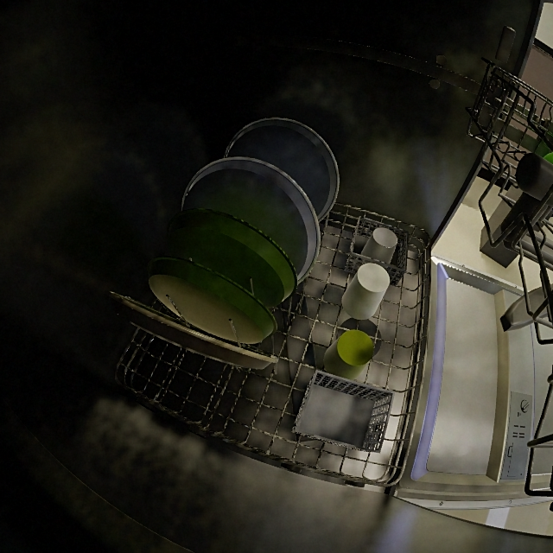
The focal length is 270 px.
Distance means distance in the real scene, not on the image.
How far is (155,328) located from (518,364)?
709mm

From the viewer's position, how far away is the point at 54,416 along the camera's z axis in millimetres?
104

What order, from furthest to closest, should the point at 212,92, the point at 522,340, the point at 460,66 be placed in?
the point at 522,340
the point at 212,92
the point at 460,66

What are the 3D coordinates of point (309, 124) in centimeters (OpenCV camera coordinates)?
(6.4, -29.0, 46.4)

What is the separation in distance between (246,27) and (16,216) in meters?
0.450

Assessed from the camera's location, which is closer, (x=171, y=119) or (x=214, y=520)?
(x=214, y=520)

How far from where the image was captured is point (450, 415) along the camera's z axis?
40.2 cm

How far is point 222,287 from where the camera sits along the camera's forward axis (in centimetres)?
27.2

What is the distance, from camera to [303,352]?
45.8 cm

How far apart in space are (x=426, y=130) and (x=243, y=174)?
1.105 feet

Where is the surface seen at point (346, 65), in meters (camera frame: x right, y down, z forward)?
(0.115, -0.348, 0.345)

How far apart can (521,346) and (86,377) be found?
871 mm

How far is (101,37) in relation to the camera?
16.3cm

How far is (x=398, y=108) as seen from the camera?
1.223ft

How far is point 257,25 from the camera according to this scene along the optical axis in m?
0.323

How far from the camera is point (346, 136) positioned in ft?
1.506
